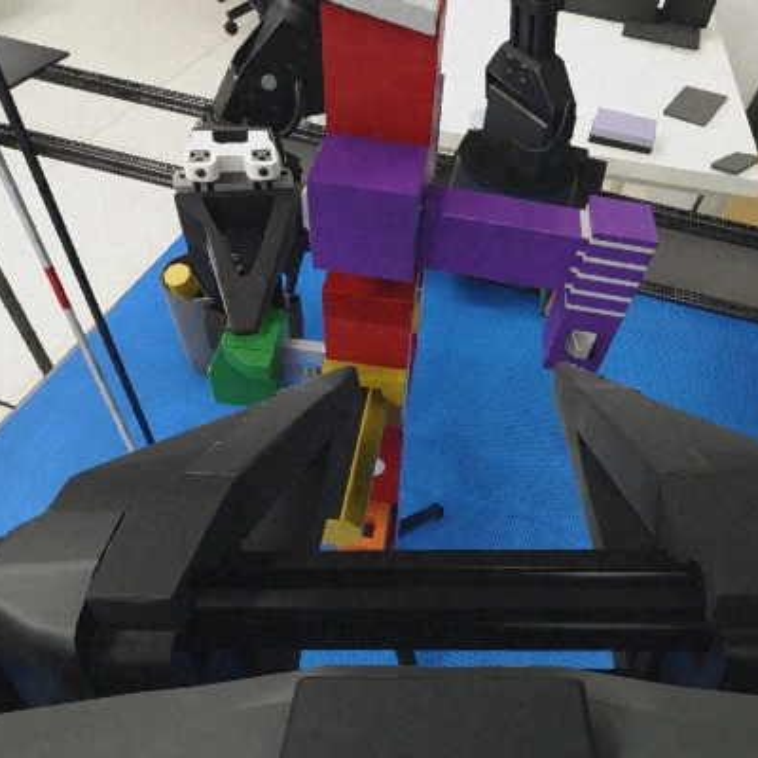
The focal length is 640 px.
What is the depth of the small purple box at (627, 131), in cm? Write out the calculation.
Real span ≈ 9.0 cm
Opposite edges: (593, 124), (655, 138)
Span in pixels = √((655 − 593)² + (138 − 124)²) = 64 px
Depth = focal length × real span ÷ span in pixels = 640 × 9.0 ÷ 64 = 90.0 cm
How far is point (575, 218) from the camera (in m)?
0.182
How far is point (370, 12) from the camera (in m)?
0.157
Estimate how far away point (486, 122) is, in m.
0.640
